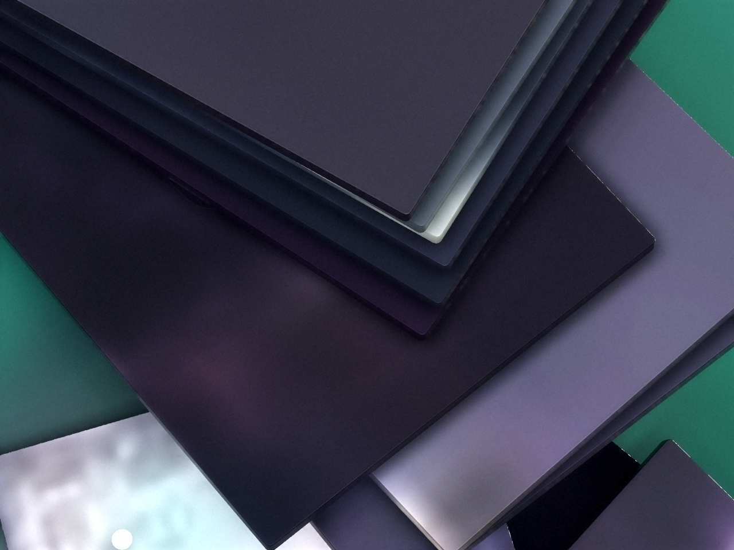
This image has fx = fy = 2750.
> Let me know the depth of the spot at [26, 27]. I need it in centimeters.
~138 cm.
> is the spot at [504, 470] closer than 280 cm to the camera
Yes.
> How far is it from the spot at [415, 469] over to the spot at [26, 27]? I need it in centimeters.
~30 cm.
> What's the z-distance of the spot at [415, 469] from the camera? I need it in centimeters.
~133 cm.
